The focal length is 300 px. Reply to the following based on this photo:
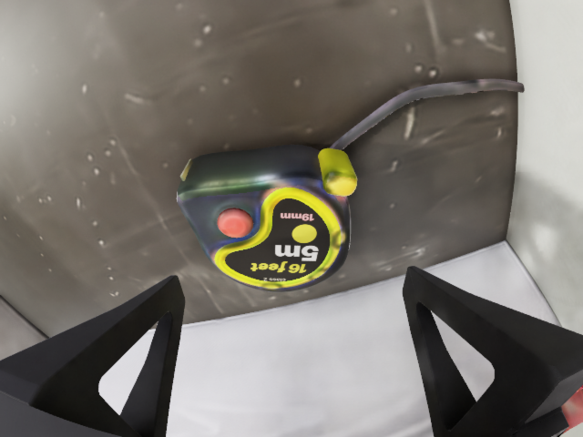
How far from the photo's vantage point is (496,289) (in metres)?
0.162

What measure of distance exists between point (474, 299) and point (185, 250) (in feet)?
0.525

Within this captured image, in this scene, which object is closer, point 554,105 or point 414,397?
point 554,105

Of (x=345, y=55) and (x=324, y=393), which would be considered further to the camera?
(x=324, y=393)

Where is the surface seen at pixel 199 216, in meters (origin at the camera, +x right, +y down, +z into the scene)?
(-0.038, -0.001, 0.122)

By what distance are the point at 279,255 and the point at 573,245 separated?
151mm

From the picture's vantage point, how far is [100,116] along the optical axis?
0.407 ft

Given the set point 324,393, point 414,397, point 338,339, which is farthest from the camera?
point 338,339

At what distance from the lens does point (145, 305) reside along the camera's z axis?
8.2 centimetres

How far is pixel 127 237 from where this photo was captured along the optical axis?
0.173 meters

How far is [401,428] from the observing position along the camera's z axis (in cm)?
12.5

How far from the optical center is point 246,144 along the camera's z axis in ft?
0.456

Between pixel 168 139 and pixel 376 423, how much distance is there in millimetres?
182

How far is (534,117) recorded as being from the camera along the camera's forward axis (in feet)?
0.373

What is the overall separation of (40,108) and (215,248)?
0.125 meters

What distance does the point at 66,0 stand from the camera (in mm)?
85

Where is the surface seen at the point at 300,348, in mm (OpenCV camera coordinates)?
(6, 85, 186)
